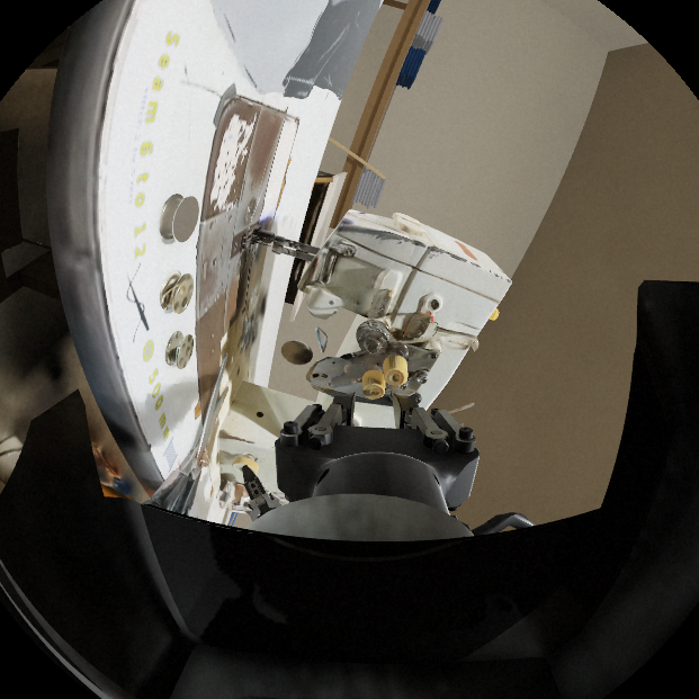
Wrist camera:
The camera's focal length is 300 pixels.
### What is the depth value of the yellow knobs seen at <390, 368>, in cm? Leave out the unit.
23.4

### Find out if the surface at <216, 185> is farther than 30 centimeters from the camera
Reply YES or NO.
NO

### depth of the surface at <408, 444>
Report lengths in cm. Leave out the unit.
12.9

### What is the distance between the camera and the surface at <259, 408>, in cm? Leave out the unit.
41.3

### how far away is the surface at <236, 439> from the camera in this shot
Report lengths in cm. Leave out the unit.
36.7

### Need depth of the surface at <406, 394> from the camera. Report lengths in cm. Leave out the unit.
29.4

### Would the surface at <244, 102> be more than 9 centimeters from the camera in this shot? Reply YES or NO.
YES

